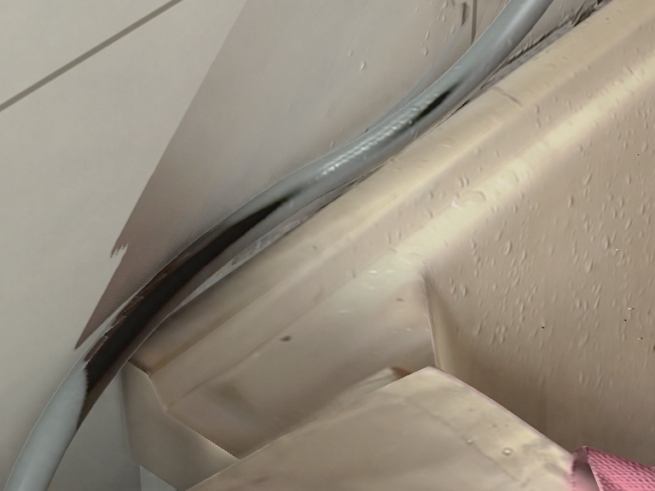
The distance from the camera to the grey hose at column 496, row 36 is 108 cm.
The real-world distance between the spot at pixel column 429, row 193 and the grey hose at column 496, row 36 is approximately 7 cm.
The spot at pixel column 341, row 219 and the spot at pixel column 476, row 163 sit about 8 cm from each other.
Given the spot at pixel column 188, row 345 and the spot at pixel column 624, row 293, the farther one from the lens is the spot at pixel column 624, row 293.
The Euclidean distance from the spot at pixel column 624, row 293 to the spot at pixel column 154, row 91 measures 35 cm.
